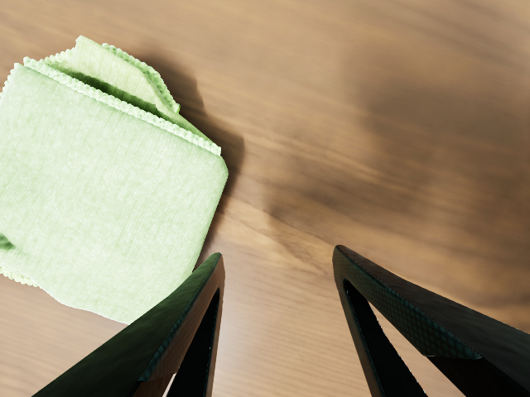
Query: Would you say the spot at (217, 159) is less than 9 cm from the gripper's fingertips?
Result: yes
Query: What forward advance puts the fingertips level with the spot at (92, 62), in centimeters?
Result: 7 cm
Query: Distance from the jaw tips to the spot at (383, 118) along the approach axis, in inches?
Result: 3 in
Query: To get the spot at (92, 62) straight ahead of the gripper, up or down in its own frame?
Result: up
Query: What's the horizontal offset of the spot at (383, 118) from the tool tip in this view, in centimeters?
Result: right 9 cm
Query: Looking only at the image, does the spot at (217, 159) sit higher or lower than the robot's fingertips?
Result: higher
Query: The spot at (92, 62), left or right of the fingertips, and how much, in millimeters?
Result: left 101 mm
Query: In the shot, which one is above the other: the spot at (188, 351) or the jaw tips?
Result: the jaw tips
